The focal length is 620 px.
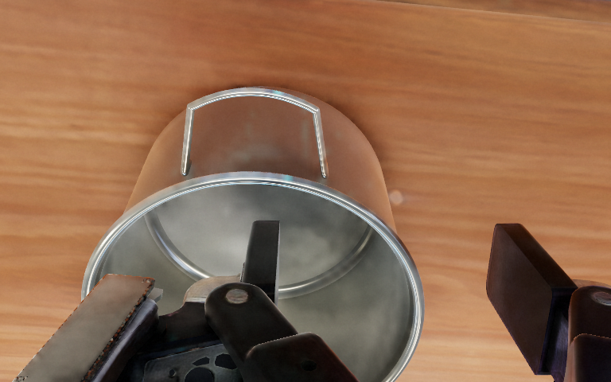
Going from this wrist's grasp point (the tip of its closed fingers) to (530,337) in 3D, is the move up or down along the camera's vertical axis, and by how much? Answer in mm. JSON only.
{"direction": "down", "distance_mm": 18}

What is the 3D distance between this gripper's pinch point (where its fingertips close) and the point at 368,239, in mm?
69

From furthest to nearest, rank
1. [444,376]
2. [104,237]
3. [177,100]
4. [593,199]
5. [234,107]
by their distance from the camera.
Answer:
[444,376], [593,199], [177,100], [234,107], [104,237]

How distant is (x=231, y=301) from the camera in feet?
0.384

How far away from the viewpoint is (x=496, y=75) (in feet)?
0.688

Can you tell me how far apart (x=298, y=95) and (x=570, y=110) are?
0.314 feet

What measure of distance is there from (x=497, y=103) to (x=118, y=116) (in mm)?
132

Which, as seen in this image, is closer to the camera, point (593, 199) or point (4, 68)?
point (4, 68)

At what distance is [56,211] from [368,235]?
0.392 feet

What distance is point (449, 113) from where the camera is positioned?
0.217 metres

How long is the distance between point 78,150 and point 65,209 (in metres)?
0.027

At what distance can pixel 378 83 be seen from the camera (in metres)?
0.211

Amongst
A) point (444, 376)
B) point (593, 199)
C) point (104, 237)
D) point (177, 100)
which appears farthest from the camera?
point (444, 376)

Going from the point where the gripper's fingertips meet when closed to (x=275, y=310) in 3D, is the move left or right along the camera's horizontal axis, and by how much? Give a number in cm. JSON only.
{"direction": "left", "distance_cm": 2.6}

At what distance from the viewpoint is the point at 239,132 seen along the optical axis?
176 millimetres

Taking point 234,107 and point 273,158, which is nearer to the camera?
point 273,158

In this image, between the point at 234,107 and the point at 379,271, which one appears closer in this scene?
the point at 234,107

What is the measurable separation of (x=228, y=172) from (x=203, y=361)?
0.056 m

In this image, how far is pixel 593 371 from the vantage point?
0.306ft

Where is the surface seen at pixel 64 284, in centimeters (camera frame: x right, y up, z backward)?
(-9.9, -3.8, -25.5)

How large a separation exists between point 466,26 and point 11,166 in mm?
167

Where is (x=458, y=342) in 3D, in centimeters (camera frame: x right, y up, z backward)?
(6.8, -6.7, -27.5)

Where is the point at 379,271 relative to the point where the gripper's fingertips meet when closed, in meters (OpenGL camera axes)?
(0.005, -0.014, -0.051)

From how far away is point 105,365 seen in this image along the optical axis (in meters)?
0.096

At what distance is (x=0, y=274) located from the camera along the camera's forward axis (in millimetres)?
252

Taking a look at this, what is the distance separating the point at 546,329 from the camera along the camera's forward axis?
0.133 m

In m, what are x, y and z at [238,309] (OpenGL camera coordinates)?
(-0.012, -0.022, -0.114)
